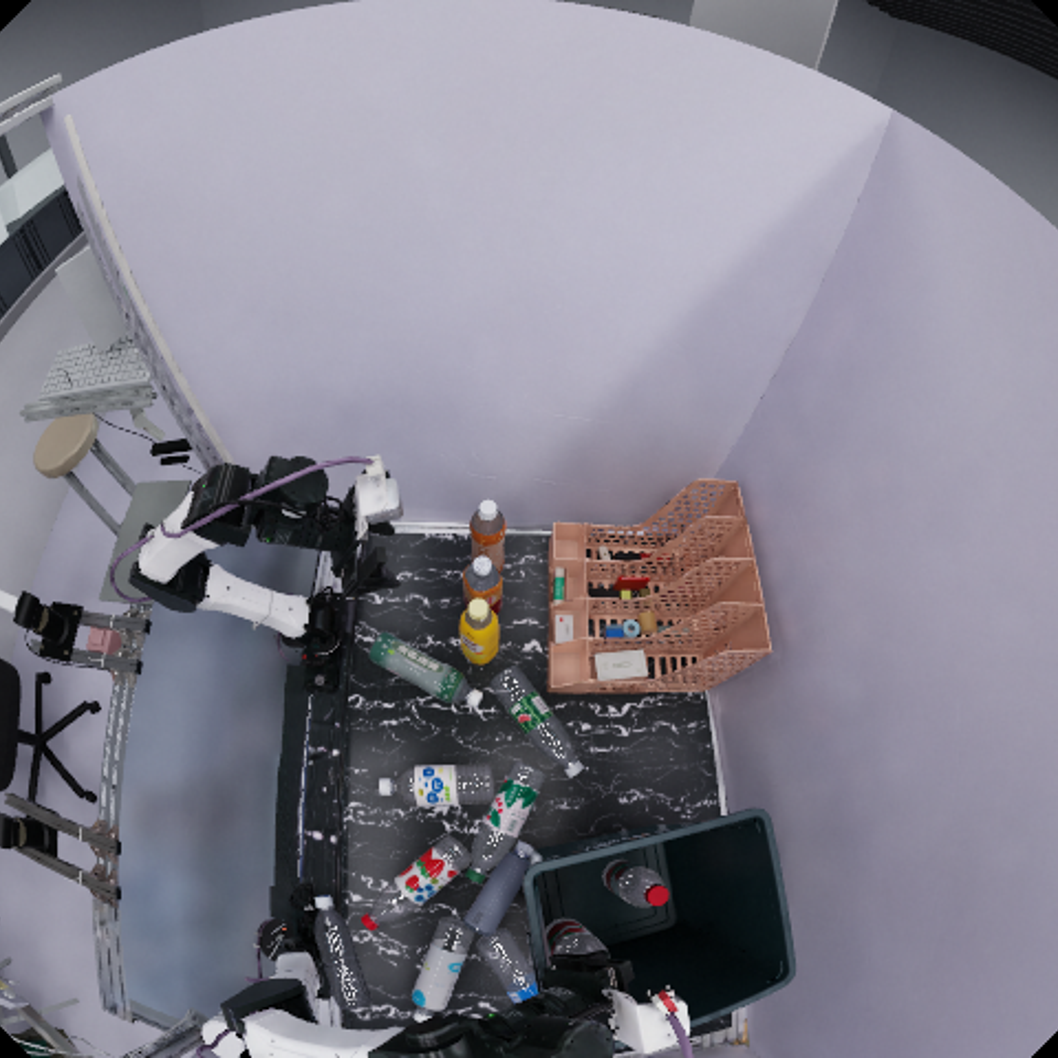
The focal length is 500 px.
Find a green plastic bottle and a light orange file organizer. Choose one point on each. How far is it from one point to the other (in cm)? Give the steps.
Green plastic bottle: pixel (448, 682), depth ~ 84.9 cm
Light orange file organizer: pixel (750, 627), depth ~ 77.6 cm
Difference in the image plane ~ 52.4 cm
Depth difference = 84.9 - 77.6 = 7.3 cm
Total distance = sqrt(difference in the image plane**2 + depth difference**2) = sqrt(52.4**2 + 7.3**2) = 52.9 cm
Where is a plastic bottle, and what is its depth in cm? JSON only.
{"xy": [503, 682], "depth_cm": 85.6}
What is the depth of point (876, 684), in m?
0.50
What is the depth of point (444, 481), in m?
1.00
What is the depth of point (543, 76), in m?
0.39
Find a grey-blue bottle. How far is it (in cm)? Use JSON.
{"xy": [497, 907], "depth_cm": 65.8}
